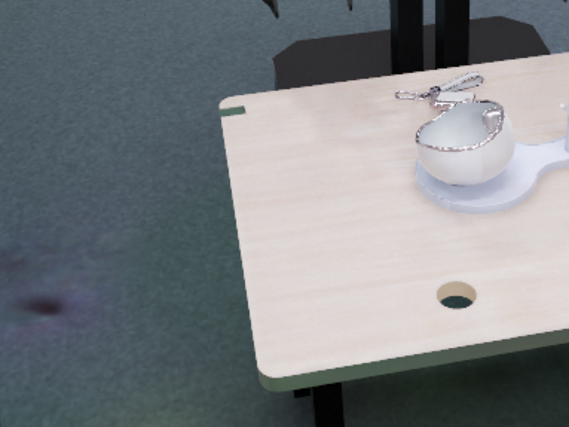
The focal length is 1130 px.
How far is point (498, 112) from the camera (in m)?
1.489
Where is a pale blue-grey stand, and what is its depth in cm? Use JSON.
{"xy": [510, 188], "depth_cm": 152.4}
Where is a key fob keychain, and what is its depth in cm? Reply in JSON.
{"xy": [449, 94], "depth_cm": 171.7}
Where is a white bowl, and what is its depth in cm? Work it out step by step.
Position in the image: (462, 151)
Endpoints: (423, 166), (510, 122)
Span in pixels = √((510 − 423)² + (166 − 122)²) = 97 px
Physical span ≈ 12.9 cm
Distance = focal length × physical span ÷ span in pixels = 1130 × 12.9 ÷ 97 = 150.3 cm
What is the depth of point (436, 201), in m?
1.516
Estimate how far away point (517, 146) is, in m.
1.602
